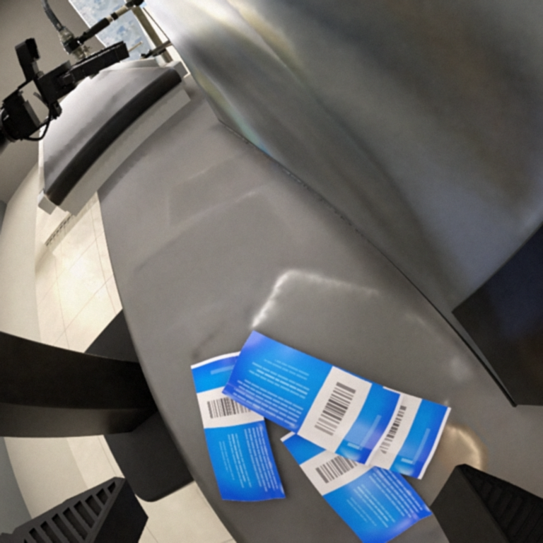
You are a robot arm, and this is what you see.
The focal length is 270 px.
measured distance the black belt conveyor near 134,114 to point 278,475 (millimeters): 499
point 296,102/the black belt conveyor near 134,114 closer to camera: point 296,102
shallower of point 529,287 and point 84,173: point 529,287
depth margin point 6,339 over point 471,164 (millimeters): 235
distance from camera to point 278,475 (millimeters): 159
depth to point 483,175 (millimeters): 69
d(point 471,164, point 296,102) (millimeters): 112
